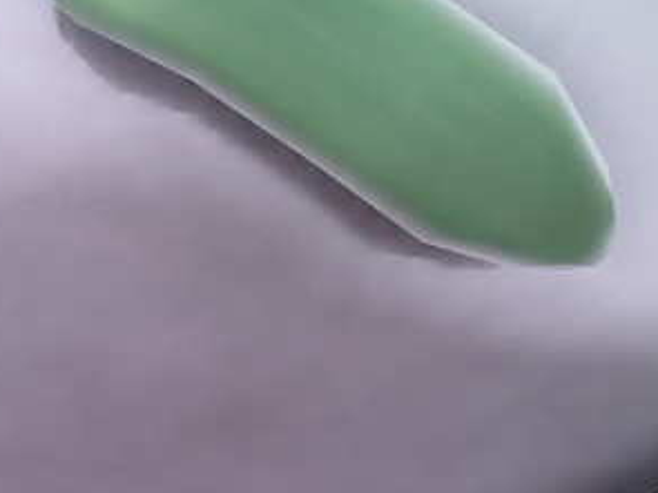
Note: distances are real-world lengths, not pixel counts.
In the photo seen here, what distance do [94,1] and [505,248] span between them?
3.6 centimetres

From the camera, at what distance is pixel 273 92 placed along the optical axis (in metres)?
0.046

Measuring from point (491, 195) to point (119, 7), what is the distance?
29 mm

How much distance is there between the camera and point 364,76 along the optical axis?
4.5 cm

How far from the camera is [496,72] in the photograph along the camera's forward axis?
0.159 feet

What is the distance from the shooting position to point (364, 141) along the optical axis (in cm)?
4.8

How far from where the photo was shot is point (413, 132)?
0.047m

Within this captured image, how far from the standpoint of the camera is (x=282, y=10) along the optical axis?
0.140 ft

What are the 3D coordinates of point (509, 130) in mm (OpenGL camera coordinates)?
(12, 8, -48)

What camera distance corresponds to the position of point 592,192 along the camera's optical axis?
2.10 inches

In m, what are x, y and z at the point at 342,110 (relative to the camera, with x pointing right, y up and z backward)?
(0.001, 0.010, -0.046)

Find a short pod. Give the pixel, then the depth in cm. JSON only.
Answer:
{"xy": [436, 166], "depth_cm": 4.8}

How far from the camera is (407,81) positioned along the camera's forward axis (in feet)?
0.150
